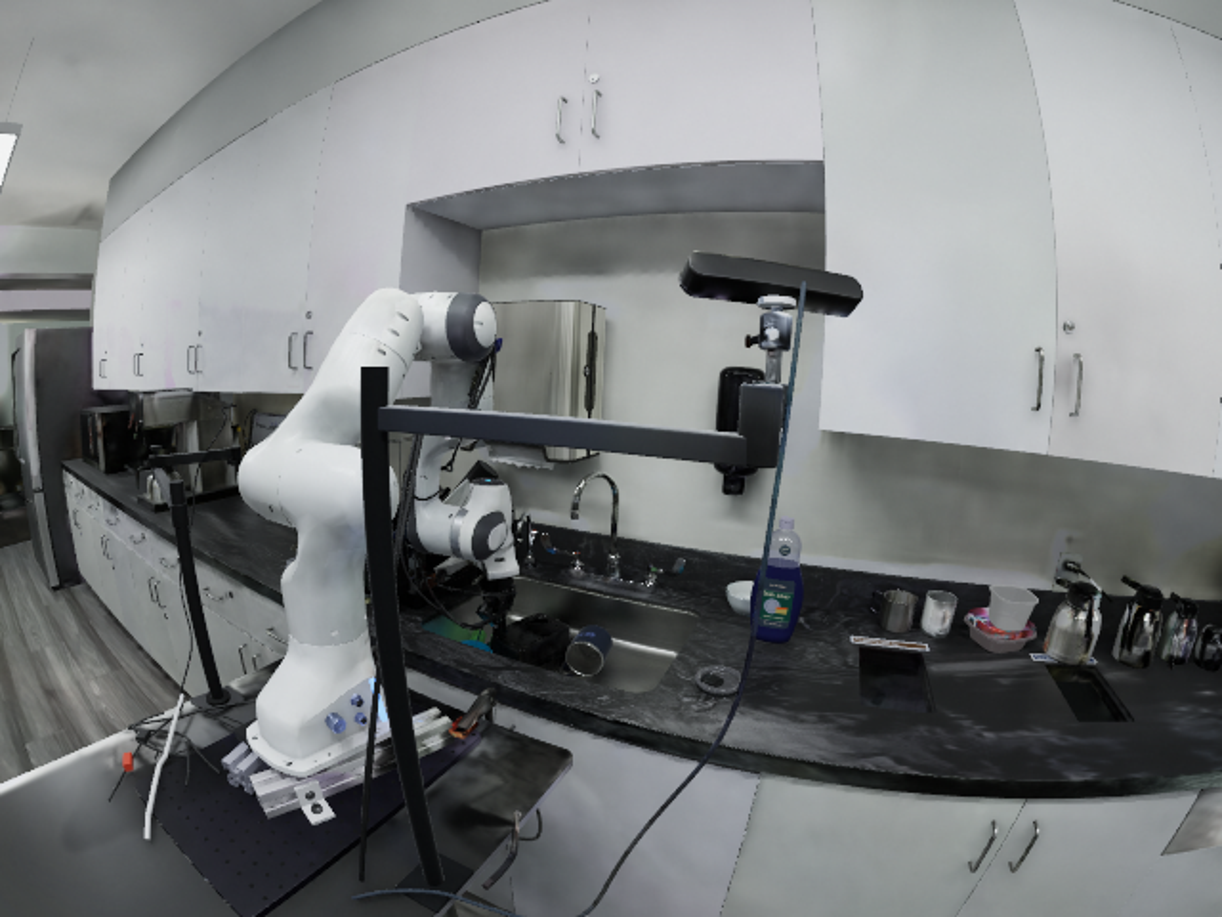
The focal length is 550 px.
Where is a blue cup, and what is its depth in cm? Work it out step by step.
Location: (585, 648)
Edges: (576, 674), (600, 626)
Apparent span = √((600 − 576)² + (674 − 626)²) = 54 px
Actual span ≈ 12.7 cm
Depth = focal length × actual span / apparent span = 550 × 12.7 / 54 = 129.4 cm
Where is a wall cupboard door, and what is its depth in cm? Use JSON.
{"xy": [524, 73], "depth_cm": 101.8}
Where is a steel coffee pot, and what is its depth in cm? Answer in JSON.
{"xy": [1072, 639], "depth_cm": 83.5}
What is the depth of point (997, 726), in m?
0.697
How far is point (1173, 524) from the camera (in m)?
0.846
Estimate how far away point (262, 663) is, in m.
1.267
